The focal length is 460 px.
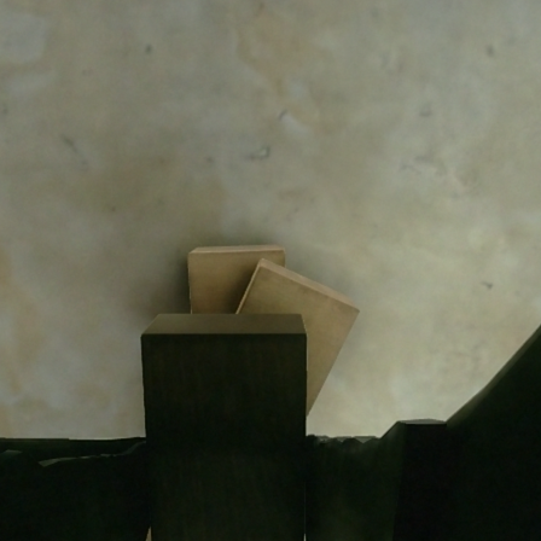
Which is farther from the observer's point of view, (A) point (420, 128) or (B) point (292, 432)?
(A) point (420, 128)

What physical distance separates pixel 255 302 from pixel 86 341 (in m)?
0.06

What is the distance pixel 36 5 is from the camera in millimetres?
124

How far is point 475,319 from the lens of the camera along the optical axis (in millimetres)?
136

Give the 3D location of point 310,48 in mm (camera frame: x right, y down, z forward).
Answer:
(11, -60, 125)

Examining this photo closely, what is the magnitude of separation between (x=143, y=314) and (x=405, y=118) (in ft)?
0.31

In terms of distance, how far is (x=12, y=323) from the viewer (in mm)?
137

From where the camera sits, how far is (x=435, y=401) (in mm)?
140

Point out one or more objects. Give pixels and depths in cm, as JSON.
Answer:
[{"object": "dark brown block", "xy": [214, 502], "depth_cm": 8.7}]

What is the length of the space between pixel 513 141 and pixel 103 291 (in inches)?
4.91

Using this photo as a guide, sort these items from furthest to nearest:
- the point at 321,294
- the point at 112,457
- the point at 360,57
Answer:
the point at 360,57, the point at 321,294, the point at 112,457

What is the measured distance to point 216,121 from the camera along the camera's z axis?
0.419 ft

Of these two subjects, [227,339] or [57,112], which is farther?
[57,112]

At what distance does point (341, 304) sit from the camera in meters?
0.10

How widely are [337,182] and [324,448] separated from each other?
0.08 m

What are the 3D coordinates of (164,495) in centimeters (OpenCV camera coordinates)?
(-2.0, 4.3, 8.6)

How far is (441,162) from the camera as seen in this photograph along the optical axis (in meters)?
0.13

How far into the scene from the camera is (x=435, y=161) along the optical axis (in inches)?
5.09
